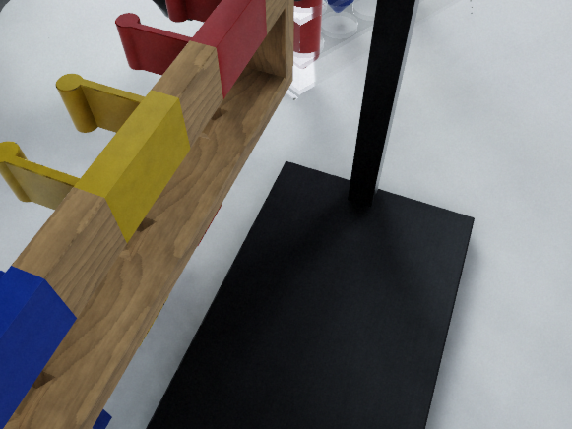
Is the camera closer to the black stand at pixel column 272, row 414 than to point column 175, row 301? Return a boolean.
Answer:
True
distance from camera to point column 197, row 377? Roughly is fine. Tell me briefly.
Answer:
From where the picture was taken, point column 197, row 377 is about 0.28 metres away.
Can you tell how far point column 324, row 194 is from the camera? Roughly is fine. Tell me briefly.
Answer:
The distance between the lens and point column 324, row 194 is 0.35 metres.
What's the distance from my viewpoint to point column 34, row 401? Roughly is fine. Tell me briefly.
Answer:
Point column 34, row 401 sits 0.16 metres from the camera.
